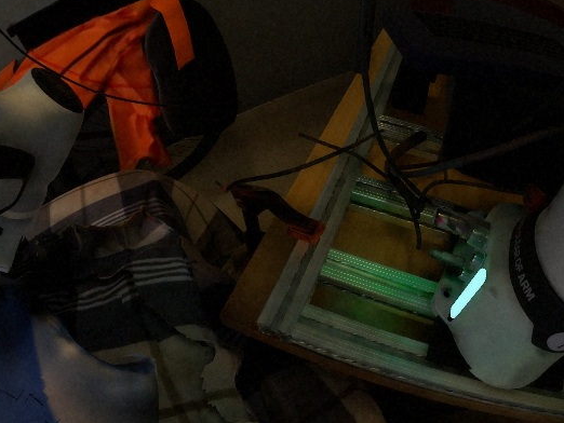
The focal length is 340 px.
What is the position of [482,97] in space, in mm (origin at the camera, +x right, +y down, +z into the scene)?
(260, -148, 367)

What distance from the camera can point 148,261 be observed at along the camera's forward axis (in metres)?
0.364

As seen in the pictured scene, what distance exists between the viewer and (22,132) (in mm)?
212

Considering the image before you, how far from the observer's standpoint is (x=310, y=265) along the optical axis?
0.359m

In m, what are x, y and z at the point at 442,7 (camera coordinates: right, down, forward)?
(0.747, -0.957, 1.246)

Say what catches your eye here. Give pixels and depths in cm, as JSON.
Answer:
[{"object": "cord", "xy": [242, 180], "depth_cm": 36.3}]

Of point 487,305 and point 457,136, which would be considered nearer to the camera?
point 487,305

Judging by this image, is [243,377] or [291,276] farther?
[243,377]

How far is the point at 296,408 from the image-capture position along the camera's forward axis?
386 mm

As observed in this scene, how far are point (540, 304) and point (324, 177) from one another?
0.353 meters

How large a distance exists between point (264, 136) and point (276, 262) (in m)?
1.393

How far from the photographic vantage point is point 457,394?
0.278m

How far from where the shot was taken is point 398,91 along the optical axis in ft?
1.857

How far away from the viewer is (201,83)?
754 mm

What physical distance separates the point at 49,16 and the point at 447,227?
93.7 cm

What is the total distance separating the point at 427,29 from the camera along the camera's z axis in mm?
356

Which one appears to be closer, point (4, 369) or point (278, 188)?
point (4, 369)

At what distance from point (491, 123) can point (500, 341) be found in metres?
0.293
